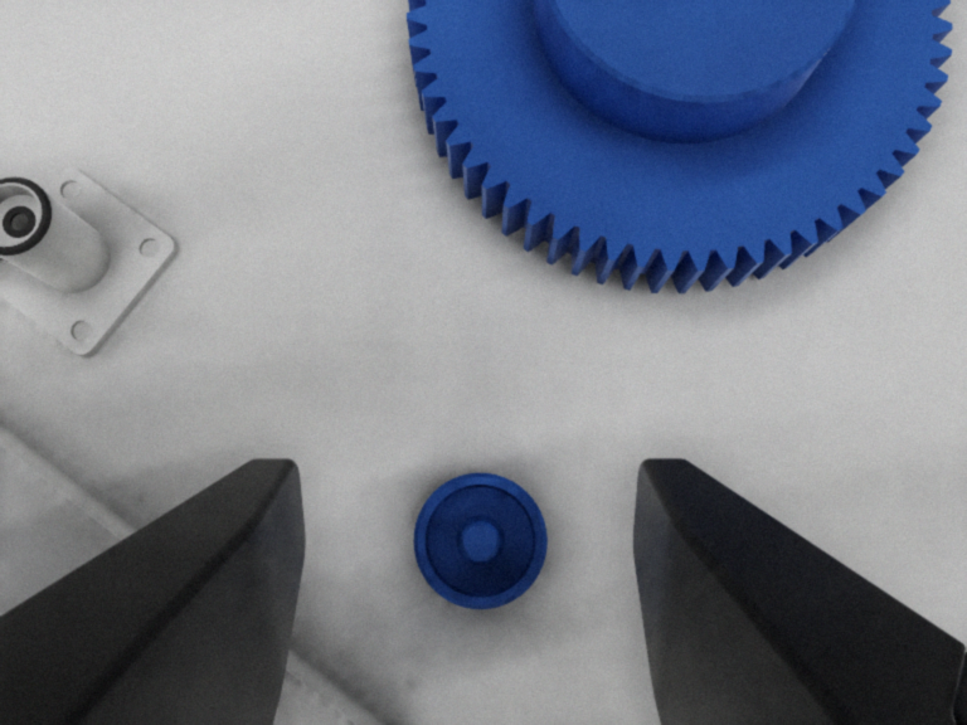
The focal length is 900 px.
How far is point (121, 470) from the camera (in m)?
0.104
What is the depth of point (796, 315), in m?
0.108
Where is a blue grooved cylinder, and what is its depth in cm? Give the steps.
Location: (455, 536)
Endpoints: (412, 541), (547, 541)
Size in pixels = 547 − 412 = 135 px
Actual size ≈ 1.3 cm
Depth = focal length × actual size / size in pixels = 900 × 1.3 / 135 = 8.7 cm
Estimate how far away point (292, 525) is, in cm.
8.0
